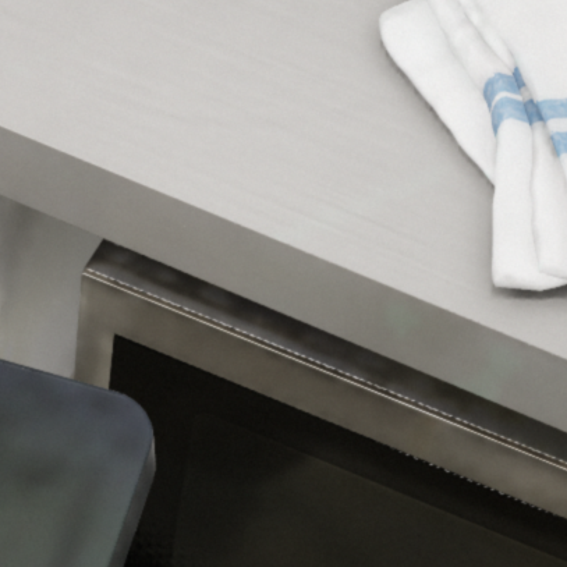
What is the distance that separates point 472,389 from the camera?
2.494 feet

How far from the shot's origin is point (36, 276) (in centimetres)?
106.1

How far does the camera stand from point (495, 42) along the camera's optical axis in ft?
2.56

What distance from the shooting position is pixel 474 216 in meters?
0.76

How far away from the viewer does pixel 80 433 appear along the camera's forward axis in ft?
2.11

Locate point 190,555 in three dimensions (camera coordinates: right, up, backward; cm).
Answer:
(-4.3, -12.5, -99.7)

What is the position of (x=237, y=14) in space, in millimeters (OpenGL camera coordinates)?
(-17, 100, -809)

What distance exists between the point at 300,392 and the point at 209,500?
0.351 feet

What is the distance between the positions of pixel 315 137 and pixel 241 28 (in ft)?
0.19

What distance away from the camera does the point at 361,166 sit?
2.526ft

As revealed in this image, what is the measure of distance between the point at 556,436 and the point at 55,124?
0.771ft

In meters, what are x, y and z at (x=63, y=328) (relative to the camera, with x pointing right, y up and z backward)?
(-0.117, -0.024, -1.148)

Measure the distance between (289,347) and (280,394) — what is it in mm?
27

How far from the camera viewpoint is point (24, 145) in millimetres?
765

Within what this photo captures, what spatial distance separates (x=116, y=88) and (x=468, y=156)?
0.13 metres

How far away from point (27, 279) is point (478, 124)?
0.34 m

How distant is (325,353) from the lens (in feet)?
2.82

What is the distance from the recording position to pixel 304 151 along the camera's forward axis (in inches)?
30.37
